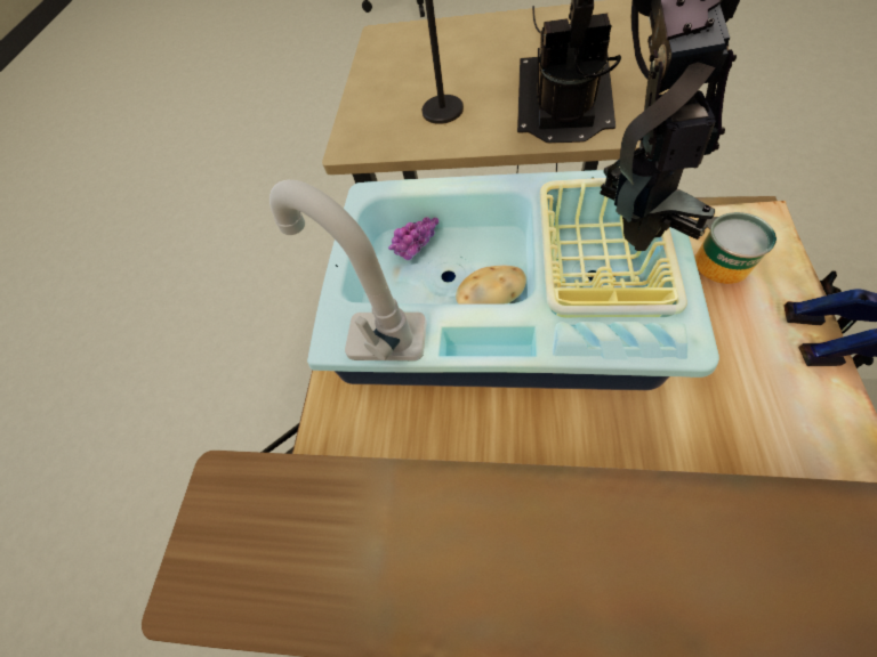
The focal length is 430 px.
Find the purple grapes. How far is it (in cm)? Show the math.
Position in the image: (412, 244)
Edge pixels: (395, 254), (428, 217)
Size in pixels = sqrt((428 - 395)**2 + (254 - 217)**2) = 50 px
Real size ~ 6.3 cm
Depth = focal length * real size / size in pixels = 430 * 6.3 / 50 = 54.2 cm
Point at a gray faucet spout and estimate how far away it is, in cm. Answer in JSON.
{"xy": [289, 200], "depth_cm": 28.4}
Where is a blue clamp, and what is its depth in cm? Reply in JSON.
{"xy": [817, 356], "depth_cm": 43.7}
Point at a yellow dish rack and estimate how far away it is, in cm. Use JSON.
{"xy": [617, 303], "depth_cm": 40.9}
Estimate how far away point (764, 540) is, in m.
0.296
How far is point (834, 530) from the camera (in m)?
0.294
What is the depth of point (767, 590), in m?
0.283
